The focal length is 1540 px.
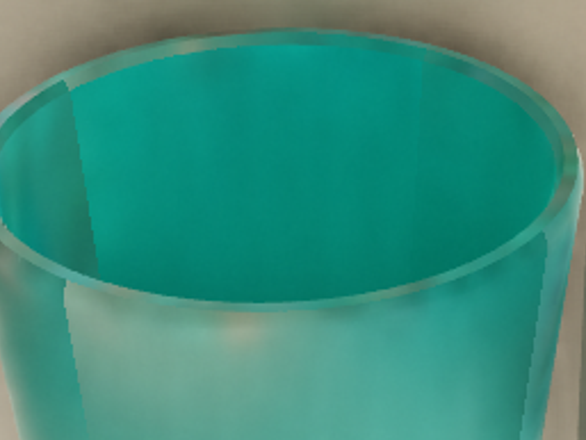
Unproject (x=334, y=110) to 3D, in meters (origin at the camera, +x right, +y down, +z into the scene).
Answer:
(0.003, -0.009, 0.121)

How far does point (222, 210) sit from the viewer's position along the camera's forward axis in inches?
4.89

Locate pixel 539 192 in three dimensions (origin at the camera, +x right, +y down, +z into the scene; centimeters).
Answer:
(1.7, -0.2, 10.6)

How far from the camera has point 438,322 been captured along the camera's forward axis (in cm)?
8.8

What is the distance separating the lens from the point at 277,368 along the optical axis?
87 mm

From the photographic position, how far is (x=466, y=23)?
0.393 ft

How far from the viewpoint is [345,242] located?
0.412ft

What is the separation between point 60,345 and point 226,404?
0.42 inches

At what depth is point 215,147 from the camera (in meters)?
0.122

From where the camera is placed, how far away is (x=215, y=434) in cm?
9.0

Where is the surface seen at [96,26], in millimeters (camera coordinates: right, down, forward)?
(-15, -15, 121)

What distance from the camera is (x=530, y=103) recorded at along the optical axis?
10.8 centimetres

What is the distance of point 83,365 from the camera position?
91mm
